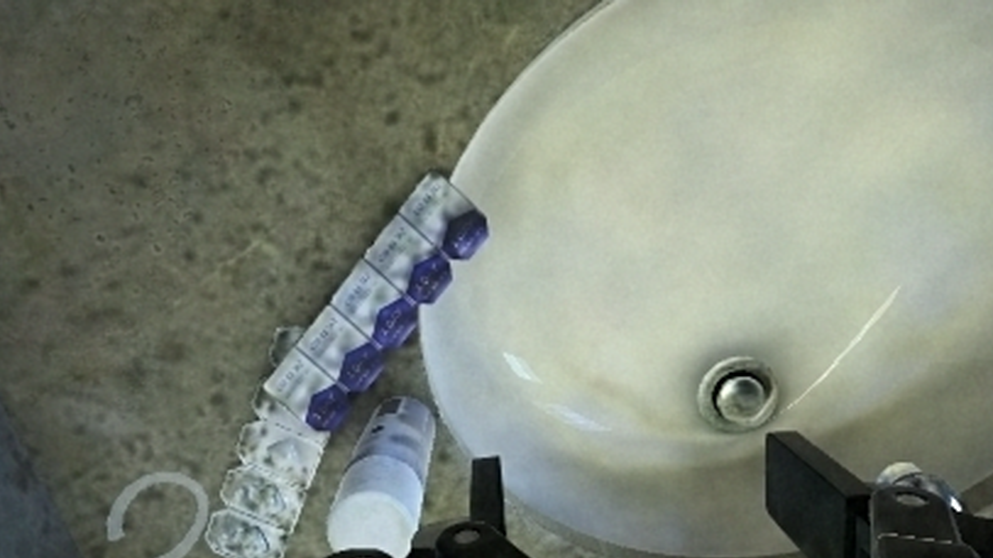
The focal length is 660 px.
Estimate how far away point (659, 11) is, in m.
0.382
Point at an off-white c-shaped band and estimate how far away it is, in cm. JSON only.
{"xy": [204, 507], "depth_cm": 37.2}
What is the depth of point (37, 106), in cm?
33.0
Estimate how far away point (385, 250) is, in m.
0.338
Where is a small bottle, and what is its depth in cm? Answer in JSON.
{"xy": [392, 427], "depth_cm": 31.5}
